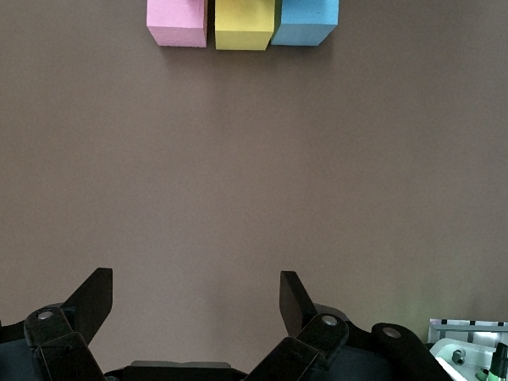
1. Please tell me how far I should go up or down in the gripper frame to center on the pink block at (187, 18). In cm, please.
20.6 up
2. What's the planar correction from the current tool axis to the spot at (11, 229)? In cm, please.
27.0 left and 4.2 down
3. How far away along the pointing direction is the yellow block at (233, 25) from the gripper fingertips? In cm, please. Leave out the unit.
15.7
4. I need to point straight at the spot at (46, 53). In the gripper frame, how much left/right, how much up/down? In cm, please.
20.7 left and 18.9 up
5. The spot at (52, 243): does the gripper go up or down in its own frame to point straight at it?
down
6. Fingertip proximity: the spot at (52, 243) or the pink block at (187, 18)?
pink block at (187, 18)
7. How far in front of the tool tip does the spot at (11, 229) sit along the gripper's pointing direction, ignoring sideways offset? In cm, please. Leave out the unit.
22.0
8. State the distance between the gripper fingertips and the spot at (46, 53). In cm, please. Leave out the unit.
35.6
